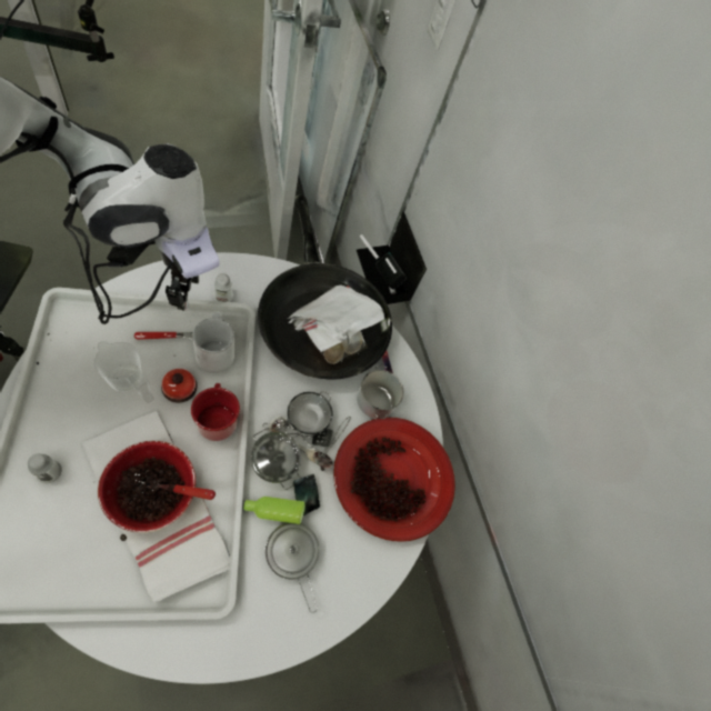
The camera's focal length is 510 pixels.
Checking: how far is the red plate seen at (426, 457) from my camera right now in centimeters? Round it. Tell me briefly. -> Depth: 112 cm.
Give the depth of the white mug seen at (218, 358) relative to the camera. In centimeters, please. Round it. Tell me briefly. -> 105 cm or so.
For this image, is the white cloth seen at (340, 316) less than 200 cm away from the camera? -> yes
The white cloth seen at (340, 316) from point (667, 403), distance in centimeters? Round it. Tell me briefly. -> 64 cm or so.
How far is point (667, 403) from where the picture was taken in centimeters? Round it. Tell me briefly. -> The camera is 72 cm from point (667, 403).
